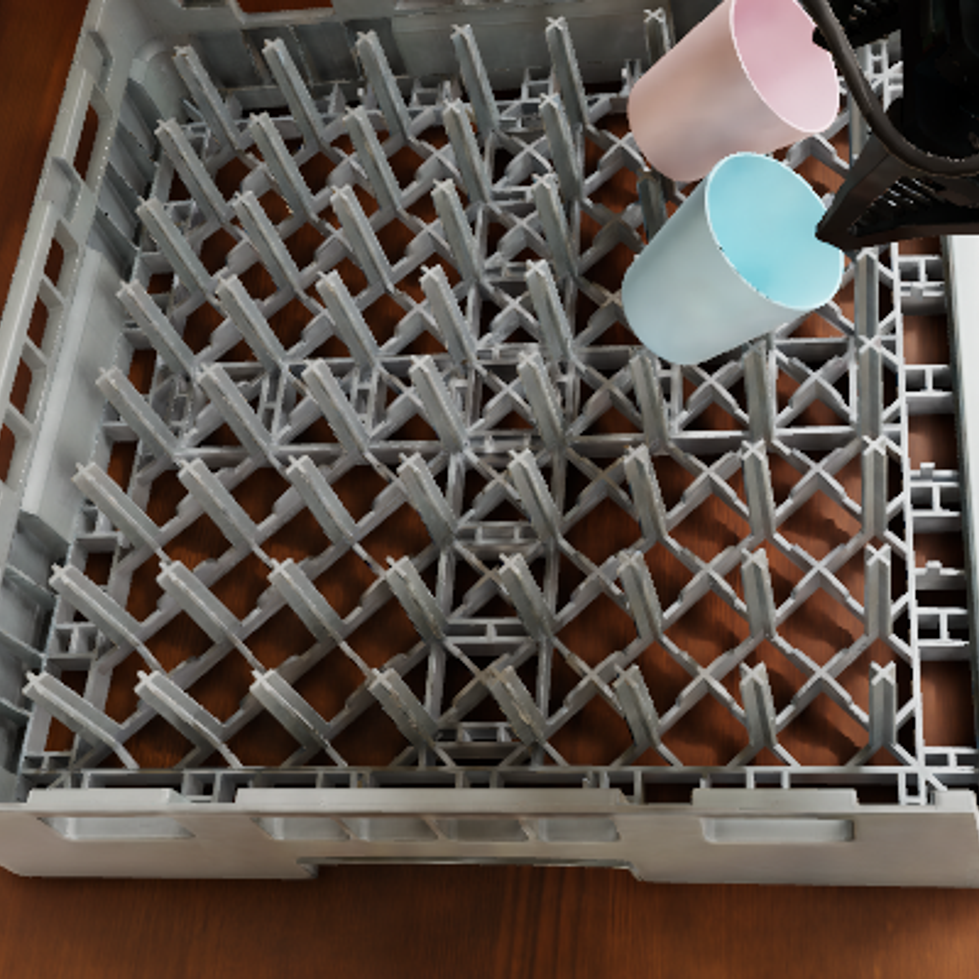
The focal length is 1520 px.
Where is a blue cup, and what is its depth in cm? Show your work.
Pixel: (774, 258)
Edge pixels: (652, 352), (813, 191)
Span in the image = √((813 − 652)² + (352 − 191)²) = 228 px
Physical span ≈ 10.2 cm
Depth = focal length × physical span / span in the image = 1520 × 10.2 / 228 = 68.0 cm
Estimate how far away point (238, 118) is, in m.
0.938
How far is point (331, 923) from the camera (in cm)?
70.0
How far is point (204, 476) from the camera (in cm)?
72.3
